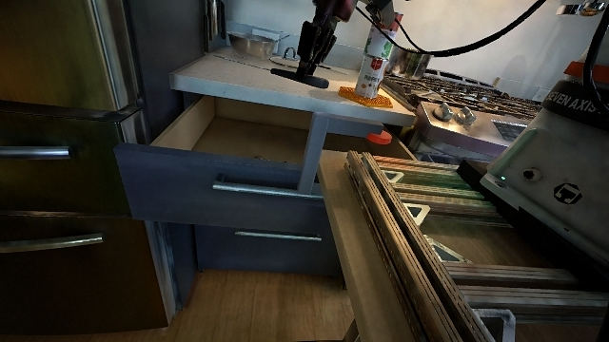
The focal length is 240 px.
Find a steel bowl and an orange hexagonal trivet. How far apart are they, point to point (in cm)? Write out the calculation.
Steel bowl: pixel (247, 47), depth ~ 88.4 cm
Orange hexagonal trivet: pixel (352, 96), depth ~ 71.6 cm
Offset in the image plane ~ 42.5 cm
Depth offset = 88.4 - 71.6 = 16.8 cm
Distance = sqrt(offset in the image plane**2 + depth offset**2) = sqrt(42.5**2 + 16.8**2) = 45.7 cm
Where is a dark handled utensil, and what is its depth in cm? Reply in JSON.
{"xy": [316, 82], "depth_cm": 47.5}
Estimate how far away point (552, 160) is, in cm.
27.5
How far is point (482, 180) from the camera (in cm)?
32.8
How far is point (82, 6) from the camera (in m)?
0.339
